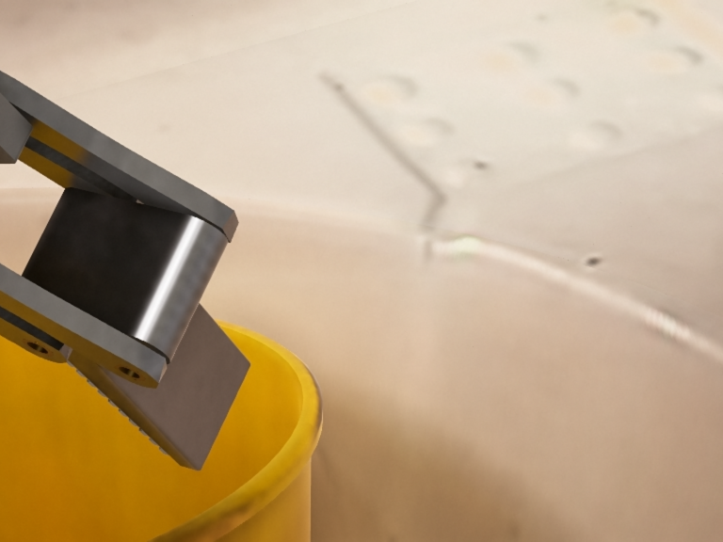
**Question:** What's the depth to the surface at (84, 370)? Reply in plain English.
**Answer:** The surface at (84, 370) has a depth from the camera of 62.6cm.

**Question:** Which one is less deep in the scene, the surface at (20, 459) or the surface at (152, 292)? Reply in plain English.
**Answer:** Comparing the surface at (20, 459) with the surface at (152, 292), the nearer to the camera is the surface at (152, 292).

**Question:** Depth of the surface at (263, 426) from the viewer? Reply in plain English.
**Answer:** The distance from the camera to the surface at (263, 426) comes out to 79.0cm.

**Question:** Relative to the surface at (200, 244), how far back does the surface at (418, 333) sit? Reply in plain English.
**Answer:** From the camera, the surface at (418, 333) is more distant than the surface at (200, 244) by 22.0cm.

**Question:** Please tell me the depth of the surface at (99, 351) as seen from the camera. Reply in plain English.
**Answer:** The z-distance from the camera to the surface at (99, 351) is 59.2cm.

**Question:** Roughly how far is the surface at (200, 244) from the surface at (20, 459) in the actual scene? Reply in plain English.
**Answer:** The vector from the surface at (200, 244) to the surface at (20, 459) has a length of 24.6cm.

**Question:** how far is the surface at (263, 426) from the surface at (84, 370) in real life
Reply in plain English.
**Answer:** The straight-line distance between the surface at (84, 370) and the surface at (263, 426) is 16.7cm.

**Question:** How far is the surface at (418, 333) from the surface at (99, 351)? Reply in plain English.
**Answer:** Straight-line distance, the surface at (418, 333) to the surface at (99, 351): 23.3cm.

